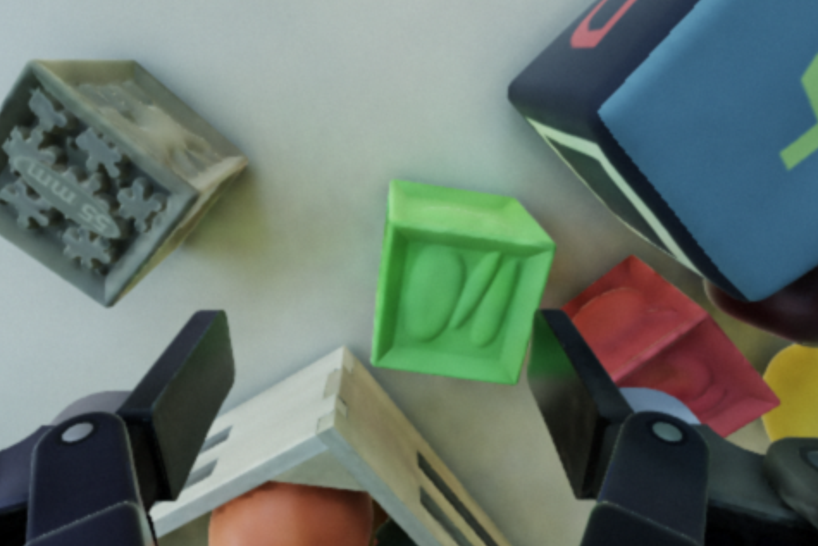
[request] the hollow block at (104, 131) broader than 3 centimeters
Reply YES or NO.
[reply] YES
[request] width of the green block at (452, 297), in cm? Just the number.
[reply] 5.4
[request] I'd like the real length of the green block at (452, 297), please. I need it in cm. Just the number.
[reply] 7.6
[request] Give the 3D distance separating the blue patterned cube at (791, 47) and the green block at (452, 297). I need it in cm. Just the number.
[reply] 10.3
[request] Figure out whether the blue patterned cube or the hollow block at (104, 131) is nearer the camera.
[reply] blue patterned cube
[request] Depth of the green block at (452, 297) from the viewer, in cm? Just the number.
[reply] 15.3
